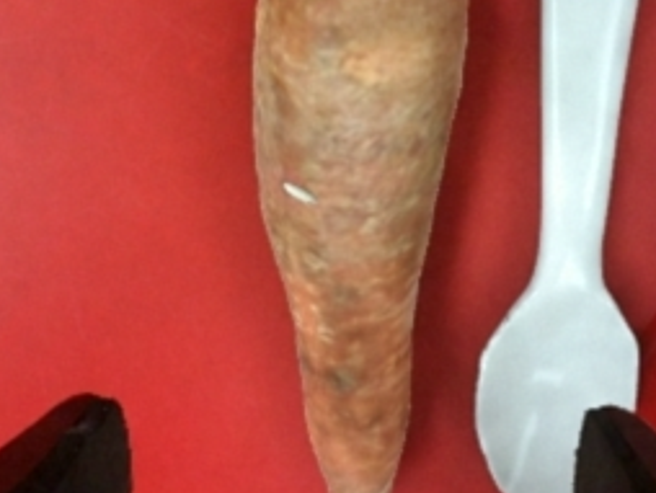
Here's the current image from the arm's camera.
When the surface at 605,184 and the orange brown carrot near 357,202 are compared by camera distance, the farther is the surface at 605,184.
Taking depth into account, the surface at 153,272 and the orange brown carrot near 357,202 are 6 cm apart.
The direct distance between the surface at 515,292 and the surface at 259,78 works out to 8 cm.
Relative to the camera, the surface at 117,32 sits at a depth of 15 cm.
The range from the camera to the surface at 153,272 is 17 cm.
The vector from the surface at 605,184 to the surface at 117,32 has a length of 9 cm.
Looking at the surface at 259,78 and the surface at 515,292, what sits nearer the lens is the surface at 259,78.
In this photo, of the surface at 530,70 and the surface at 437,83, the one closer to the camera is the surface at 437,83.
